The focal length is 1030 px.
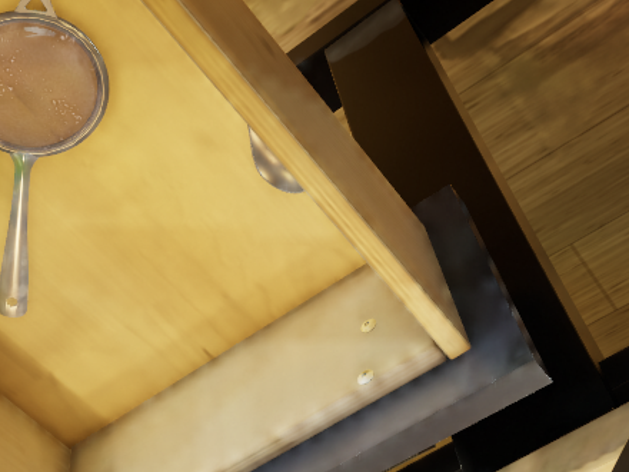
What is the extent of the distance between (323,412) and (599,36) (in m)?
0.810

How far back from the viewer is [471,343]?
50.6 cm

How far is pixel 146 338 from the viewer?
23.01 inches

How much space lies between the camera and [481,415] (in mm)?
494

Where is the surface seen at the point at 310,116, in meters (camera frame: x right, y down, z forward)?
(-0.002, -0.055, 0.480)

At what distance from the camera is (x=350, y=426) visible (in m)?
0.514

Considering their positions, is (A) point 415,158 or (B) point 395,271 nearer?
(B) point 395,271

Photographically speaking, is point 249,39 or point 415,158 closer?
point 249,39

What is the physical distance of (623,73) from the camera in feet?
4.033

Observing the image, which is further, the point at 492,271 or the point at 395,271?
the point at 492,271

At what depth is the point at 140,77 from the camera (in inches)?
19.50

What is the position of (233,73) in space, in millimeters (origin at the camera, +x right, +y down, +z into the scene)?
(-32, -63, 405)

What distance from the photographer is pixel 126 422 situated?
60.7 cm

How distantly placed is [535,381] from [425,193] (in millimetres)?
244

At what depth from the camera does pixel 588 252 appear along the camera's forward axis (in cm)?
136.7

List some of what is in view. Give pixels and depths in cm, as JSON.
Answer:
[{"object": "strainer", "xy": [43, 66], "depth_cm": 46.8}]

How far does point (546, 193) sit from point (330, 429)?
2.774ft

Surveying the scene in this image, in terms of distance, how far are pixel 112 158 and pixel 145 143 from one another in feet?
0.061
